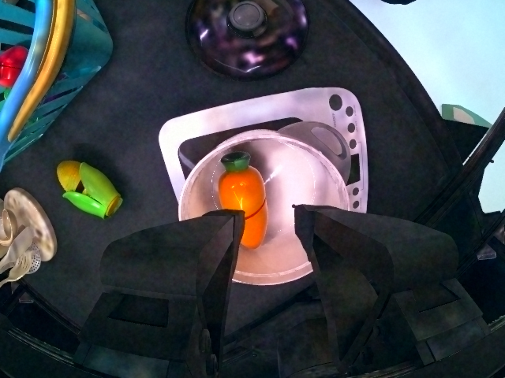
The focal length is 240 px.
How close are the fingertips to the toy ladle, distance-wise? -> 0.370 metres.
Along the approach axis, how far is the orange carrot at (259, 228) ahead of the jaws? -> 0.050 metres.
in gripper frame, up/down to the orange carrot at (259, 228)? -> 0.047 metres down.
What move do the gripper fingers need, in their own frame, to reach the toy turner at (13, 254)? -> 0.355 metres to the left, 0.117 metres down and 0.048 metres forward.
